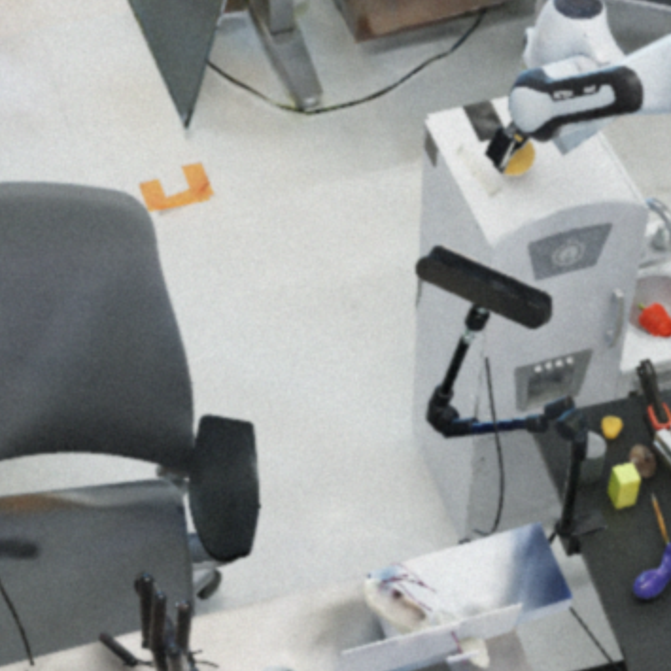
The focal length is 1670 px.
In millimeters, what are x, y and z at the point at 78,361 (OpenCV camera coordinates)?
(-374, 38, 2427)

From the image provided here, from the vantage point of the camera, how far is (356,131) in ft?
12.531

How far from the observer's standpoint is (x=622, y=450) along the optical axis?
2354 mm

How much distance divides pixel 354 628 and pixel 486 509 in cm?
96.8

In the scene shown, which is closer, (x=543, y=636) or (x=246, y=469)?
(x=246, y=469)

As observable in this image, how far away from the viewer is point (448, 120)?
2.636m

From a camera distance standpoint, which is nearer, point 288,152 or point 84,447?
point 84,447

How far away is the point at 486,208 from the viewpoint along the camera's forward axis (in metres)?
2.510

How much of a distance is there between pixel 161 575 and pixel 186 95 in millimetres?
1608

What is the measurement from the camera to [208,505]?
2246 mm

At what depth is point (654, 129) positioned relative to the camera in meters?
3.813

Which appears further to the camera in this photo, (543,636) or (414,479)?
(414,479)

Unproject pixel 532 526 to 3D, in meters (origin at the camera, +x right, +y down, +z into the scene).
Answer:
(0.247, 0.239, 2.098)

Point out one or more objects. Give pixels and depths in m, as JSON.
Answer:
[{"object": "yellow block", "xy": [624, 481], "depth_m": 2.247}, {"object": "purple toy eggplant", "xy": [643, 588], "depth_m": 2.176}]

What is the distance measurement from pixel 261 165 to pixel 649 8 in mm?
925

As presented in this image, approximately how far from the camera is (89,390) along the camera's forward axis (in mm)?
2464

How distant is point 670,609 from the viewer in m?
2.192

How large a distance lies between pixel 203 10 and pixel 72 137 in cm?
43.0
